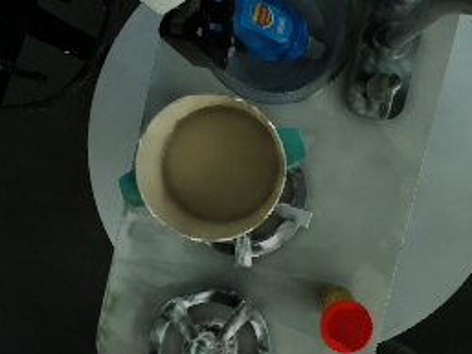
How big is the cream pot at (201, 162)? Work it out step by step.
True span ≈ 12.7 cm
Edge pixels: (143, 132), (277, 201)
Span in the image = √((277 − 143)² + (201 − 132)²) = 151 px
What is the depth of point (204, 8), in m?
0.259
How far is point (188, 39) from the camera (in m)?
0.225
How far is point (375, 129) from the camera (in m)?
0.381
